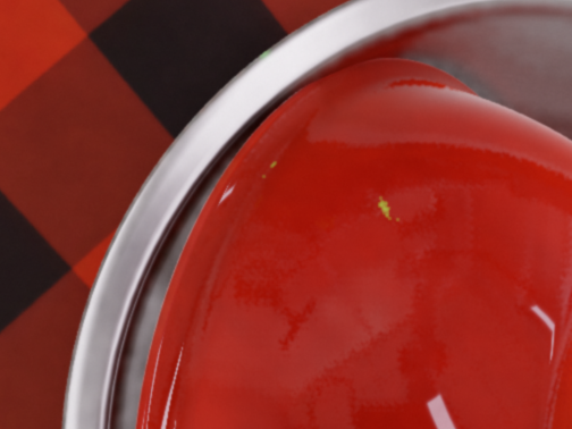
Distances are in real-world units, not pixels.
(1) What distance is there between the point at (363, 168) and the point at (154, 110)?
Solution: Around 9.8 cm
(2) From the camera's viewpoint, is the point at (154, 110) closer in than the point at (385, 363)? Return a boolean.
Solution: False
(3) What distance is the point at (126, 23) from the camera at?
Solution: Around 26.7 cm
